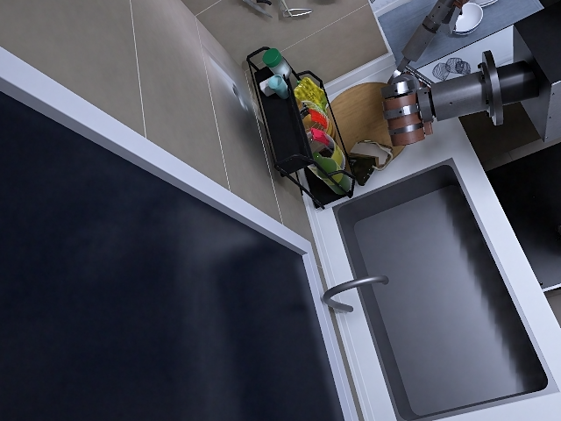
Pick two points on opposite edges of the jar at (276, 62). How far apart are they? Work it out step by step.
Actual size ≈ 11.5 cm
Edges: (265, 51), (290, 76)
Size in the image = sqrt((290 - 265)^2 + (76 - 51)^2) = 35 px
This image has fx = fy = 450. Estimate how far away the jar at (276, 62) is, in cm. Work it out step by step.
Distance from the camera = focal length * actual size / size in the image = 450 * 11.5 / 35 = 147.9 cm
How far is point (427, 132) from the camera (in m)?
1.145
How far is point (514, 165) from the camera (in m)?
1.878
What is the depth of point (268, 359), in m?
0.947
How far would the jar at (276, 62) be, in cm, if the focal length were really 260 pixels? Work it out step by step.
Distance from the camera = focal length * actual size / size in the image = 260 * 11.5 / 35 = 85.4 cm
